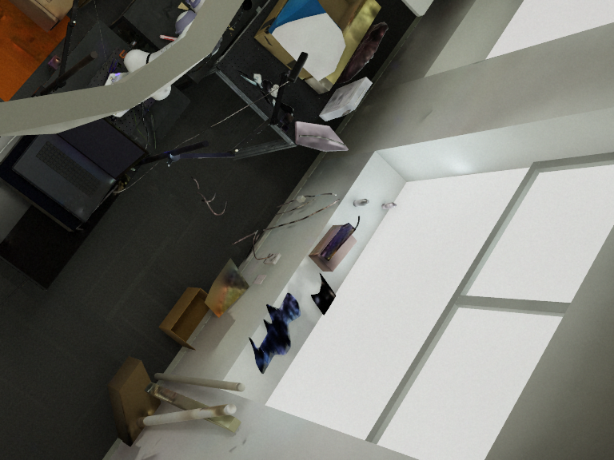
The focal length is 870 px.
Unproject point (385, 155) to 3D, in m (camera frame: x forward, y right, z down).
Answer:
(5.004, 0.451, -0.428)

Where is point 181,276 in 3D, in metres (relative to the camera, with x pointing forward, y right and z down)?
(5.213, -0.746, 0.279)

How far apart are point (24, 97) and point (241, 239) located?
4.955 feet

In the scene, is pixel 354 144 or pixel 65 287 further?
pixel 354 144

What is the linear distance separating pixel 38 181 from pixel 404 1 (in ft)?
7.935

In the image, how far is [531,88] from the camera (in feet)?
13.551

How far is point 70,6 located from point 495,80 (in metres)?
2.283

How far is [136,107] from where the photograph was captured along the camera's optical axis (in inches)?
169.97

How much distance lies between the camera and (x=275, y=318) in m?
4.650

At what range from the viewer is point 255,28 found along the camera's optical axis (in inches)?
179.25

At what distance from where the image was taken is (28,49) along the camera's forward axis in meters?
4.813

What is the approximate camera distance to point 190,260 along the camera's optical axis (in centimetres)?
524.2

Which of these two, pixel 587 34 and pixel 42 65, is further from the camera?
pixel 42 65

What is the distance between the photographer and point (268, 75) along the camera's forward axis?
4583 mm

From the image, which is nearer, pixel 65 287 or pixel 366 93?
pixel 65 287

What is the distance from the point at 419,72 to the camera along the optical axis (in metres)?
5.347

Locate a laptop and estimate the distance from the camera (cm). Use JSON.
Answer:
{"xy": [73, 172], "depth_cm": 404.3}

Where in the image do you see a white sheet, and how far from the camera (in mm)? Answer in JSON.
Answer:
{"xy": [323, 34], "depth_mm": 4522}

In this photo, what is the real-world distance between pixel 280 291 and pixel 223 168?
1.035 metres
